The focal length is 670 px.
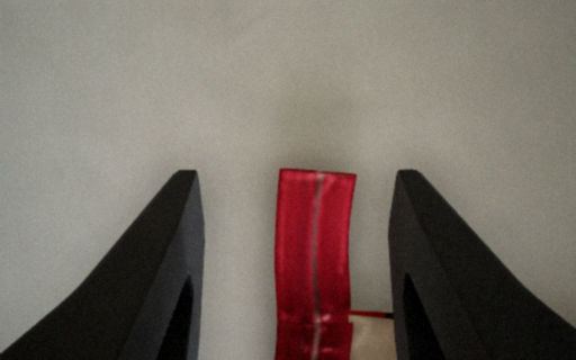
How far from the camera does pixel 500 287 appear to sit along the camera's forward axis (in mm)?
67

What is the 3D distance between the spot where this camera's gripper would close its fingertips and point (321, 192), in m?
0.009

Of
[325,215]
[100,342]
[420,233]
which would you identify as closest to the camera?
[100,342]

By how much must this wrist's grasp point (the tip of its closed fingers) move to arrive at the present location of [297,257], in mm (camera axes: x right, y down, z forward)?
(0, 10, 11)

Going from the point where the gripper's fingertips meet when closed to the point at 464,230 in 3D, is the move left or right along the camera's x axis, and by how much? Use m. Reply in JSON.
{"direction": "right", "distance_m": 0.019}

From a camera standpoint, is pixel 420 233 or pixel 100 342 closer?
pixel 100 342

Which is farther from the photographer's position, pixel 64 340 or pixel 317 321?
pixel 317 321

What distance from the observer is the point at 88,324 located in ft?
0.202

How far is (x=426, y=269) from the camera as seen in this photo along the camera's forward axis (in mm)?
78

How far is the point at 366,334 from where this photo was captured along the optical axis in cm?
11.9

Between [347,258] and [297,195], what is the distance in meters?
0.015

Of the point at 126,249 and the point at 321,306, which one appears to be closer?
the point at 126,249

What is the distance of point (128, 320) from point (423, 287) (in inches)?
1.41

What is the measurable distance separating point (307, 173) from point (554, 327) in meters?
0.055

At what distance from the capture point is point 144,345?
67 mm

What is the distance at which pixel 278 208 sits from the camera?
0.367 ft

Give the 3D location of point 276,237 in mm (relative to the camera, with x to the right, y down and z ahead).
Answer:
(-2, 10, 113)

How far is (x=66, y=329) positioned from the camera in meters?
0.061

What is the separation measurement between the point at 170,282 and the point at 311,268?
0.041 meters

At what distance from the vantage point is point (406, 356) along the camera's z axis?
92 mm

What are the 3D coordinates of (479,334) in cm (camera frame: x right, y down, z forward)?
(1.7, 1.4, 6.0)

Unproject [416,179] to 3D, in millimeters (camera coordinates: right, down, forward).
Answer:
(18, 0, 93)

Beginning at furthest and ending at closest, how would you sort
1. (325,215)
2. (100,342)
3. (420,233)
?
1. (325,215)
2. (420,233)
3. (100,342)

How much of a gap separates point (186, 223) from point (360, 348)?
4.8cm

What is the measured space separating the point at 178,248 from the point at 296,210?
0.110ft

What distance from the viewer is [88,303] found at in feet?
0.213
